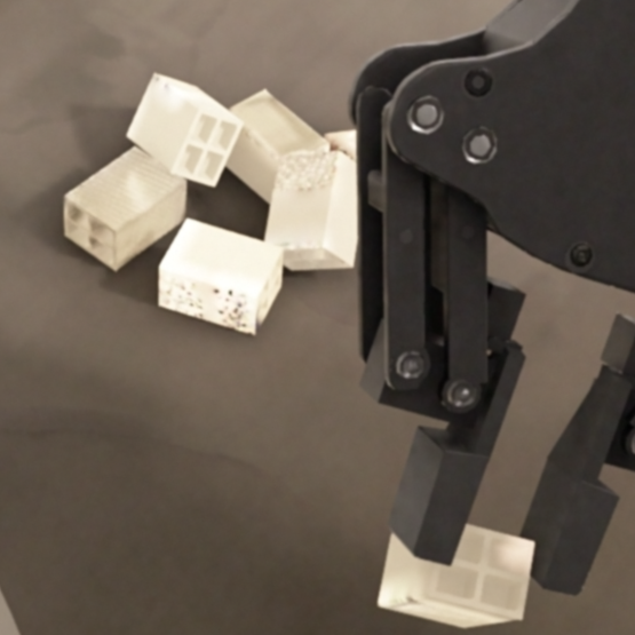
[request] How far is the loose cream connector block seen at 124,224 from where the picture was taken? I need it in mm.
[reply] 506 millimetres.
[request] Hey, which is nearer the camera, pixel 319,143 or pixel 612,102?
[reply] Pixel 612,102.
[request] Which object lies further away from the lens, pixel 322,225 or pixel 411,271?
[reply] Pixel 322,225.
[request] Depth of pixel 453,148 from the viewer? I need it in mm.
[reply] 337 millimetres.
[request] depth from camera for pixel 507,116
I need it in mm.
[reply] 338 millimetres.
